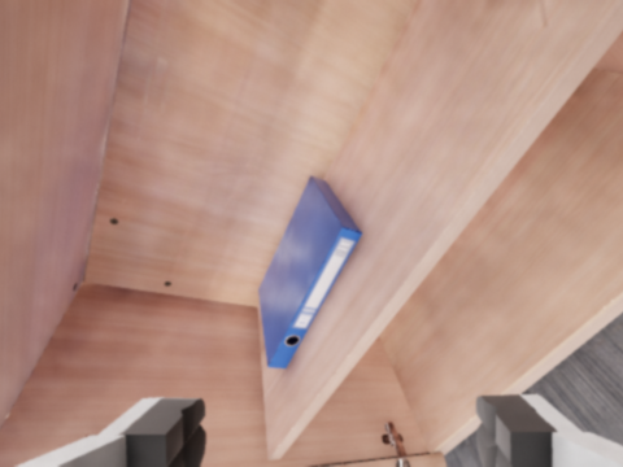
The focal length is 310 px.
Move the jaws to point at point (460, 196): how far each way in centimeters?
Right by 12.3cm / up by 8.7cm

Is point (36, 125) to your left, gripper-wise? Reply YES or NO.
YES

gripper pushed 40cm where it points... still short of point (36, 125)? Reply YES or NO.
NO

What's the along-axis gap between the gripper tips and point (460, 196) in centimeters?
26.1cm

